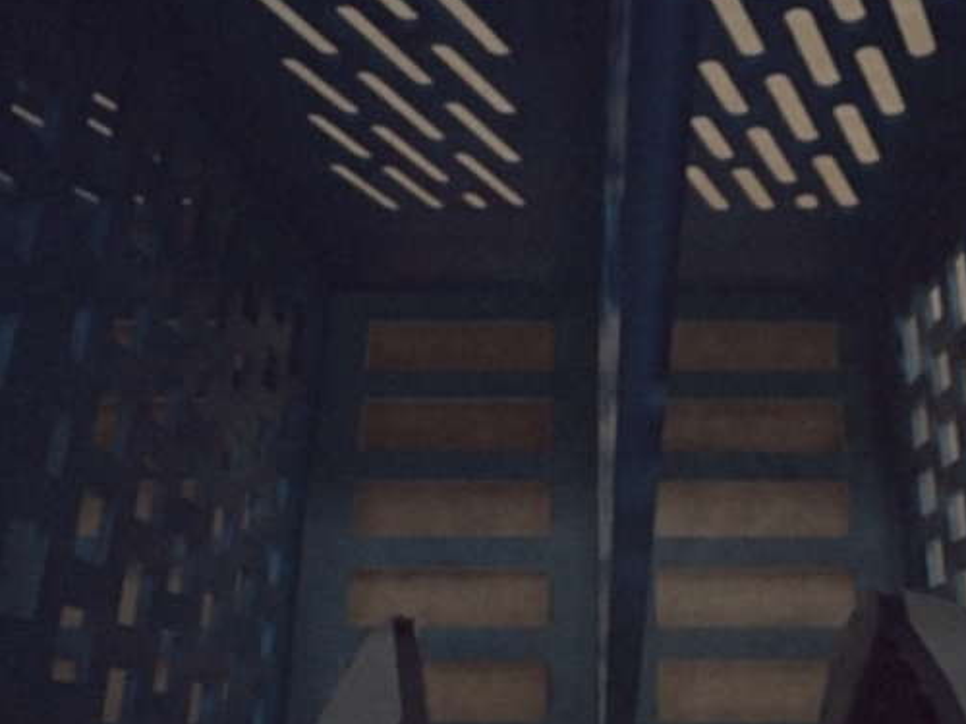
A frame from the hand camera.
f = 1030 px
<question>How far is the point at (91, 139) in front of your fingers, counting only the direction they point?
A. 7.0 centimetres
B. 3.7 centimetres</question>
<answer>A</answer>
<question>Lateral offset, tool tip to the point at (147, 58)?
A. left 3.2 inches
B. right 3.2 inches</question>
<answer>A</answer>
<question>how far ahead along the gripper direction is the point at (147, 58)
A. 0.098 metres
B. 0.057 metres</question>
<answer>A</answer>
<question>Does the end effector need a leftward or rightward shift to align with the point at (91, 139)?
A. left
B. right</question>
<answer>A</answer>
